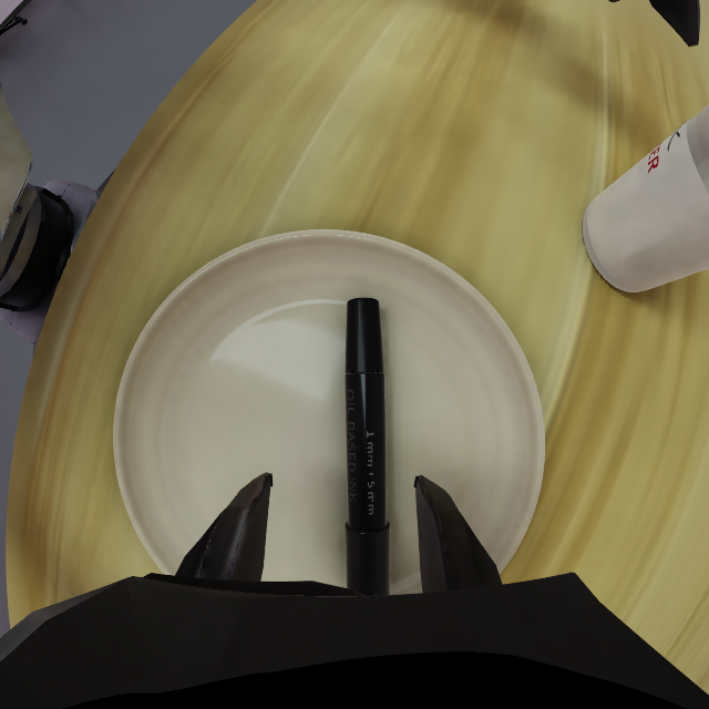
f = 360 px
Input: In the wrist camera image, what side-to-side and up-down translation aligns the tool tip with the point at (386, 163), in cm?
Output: Right by 2.0 cm and up by 9.7 cm
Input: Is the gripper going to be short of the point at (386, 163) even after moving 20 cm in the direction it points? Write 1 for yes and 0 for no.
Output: 0
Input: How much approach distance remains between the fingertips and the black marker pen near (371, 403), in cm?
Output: ~3.6 cm
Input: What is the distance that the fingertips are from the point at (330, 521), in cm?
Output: ~5.7 cm
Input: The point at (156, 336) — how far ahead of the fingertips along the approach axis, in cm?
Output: ~5.6 cm
